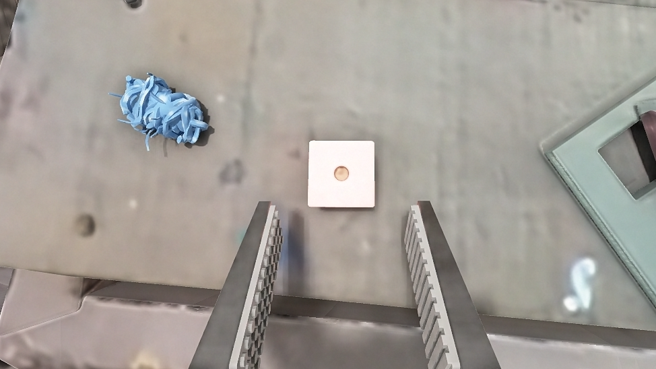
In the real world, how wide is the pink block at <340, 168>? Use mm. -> 29 mm.
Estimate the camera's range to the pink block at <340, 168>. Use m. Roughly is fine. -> 0.14 m.
